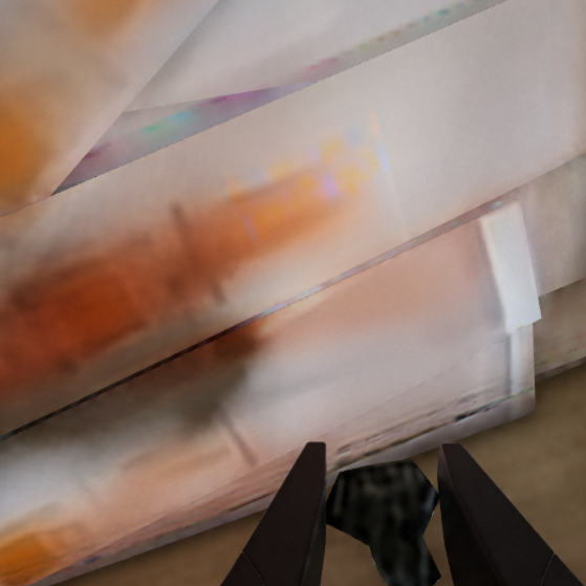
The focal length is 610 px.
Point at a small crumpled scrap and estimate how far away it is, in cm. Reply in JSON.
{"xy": [399, 506], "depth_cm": 13.0}
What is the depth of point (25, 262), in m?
0.130
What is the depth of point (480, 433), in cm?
21.0
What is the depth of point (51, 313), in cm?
13.6
